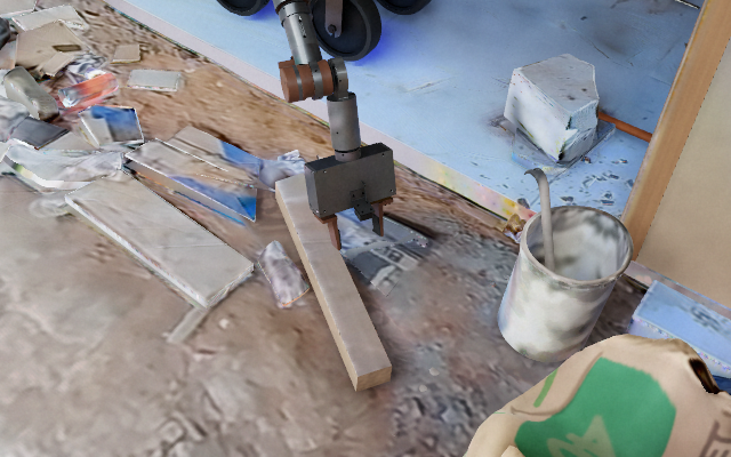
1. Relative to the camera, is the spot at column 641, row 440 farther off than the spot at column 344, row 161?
No.
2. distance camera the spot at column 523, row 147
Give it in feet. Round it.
6 ft.
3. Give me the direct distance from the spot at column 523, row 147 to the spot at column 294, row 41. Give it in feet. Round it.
2 ft.
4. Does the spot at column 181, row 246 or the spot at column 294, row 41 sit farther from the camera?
The spot at column 181, row 246.
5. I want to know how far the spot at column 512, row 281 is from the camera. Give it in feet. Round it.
5 ft.
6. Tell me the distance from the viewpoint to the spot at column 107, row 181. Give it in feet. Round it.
6 ft.
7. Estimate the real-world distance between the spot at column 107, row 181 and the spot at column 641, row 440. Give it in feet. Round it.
4 ft.
